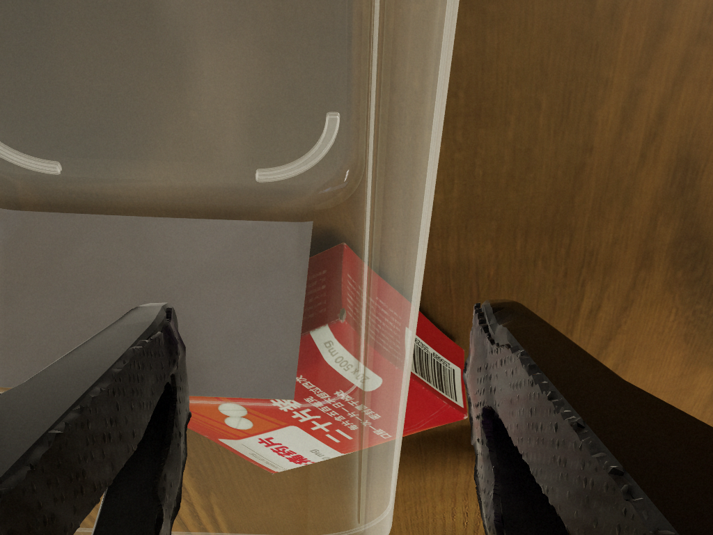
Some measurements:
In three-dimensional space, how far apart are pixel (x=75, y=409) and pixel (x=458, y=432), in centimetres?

Roughly 26.1 cm in a straight line.

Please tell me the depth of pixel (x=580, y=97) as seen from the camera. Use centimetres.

About 18.6 cm from the camera.

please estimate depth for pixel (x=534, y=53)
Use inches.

7.0 in.

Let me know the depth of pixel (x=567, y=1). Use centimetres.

Looks like 16.7 cm.

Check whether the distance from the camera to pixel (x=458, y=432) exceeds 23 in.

no

